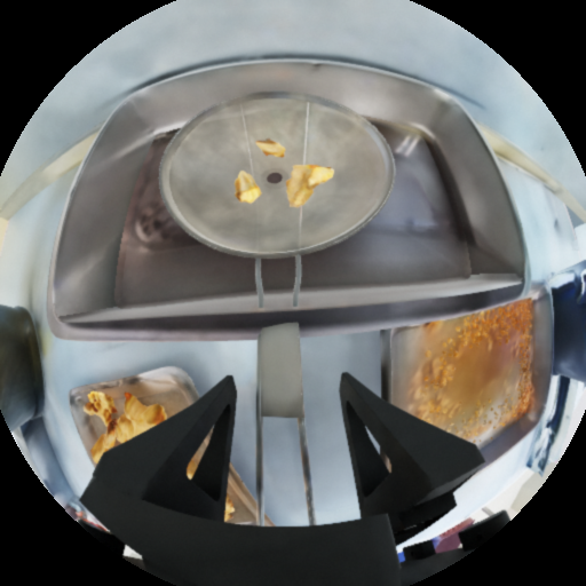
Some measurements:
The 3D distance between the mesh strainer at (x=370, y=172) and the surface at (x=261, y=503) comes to 28 centimetres.
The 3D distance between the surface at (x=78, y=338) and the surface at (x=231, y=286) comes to 16 centimetres.
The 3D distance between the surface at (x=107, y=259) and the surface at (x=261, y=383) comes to 23 centimetres.
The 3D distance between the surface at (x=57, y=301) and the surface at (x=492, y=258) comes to 48 centimetres.
